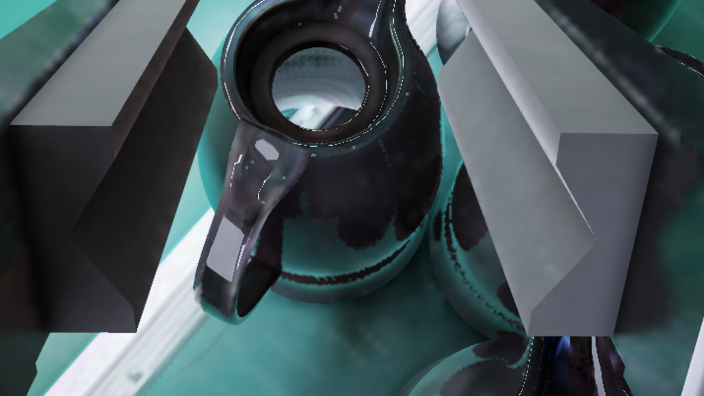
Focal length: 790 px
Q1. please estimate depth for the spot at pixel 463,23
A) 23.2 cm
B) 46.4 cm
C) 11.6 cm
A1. B) 46.4 cm

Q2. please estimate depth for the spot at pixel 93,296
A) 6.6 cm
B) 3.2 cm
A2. A) 6.6 cm

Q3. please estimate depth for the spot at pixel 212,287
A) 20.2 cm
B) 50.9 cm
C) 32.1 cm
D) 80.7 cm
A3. C) 32.1 cm

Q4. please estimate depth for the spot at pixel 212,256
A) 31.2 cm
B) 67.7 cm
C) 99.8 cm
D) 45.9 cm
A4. A) 31.2 cm

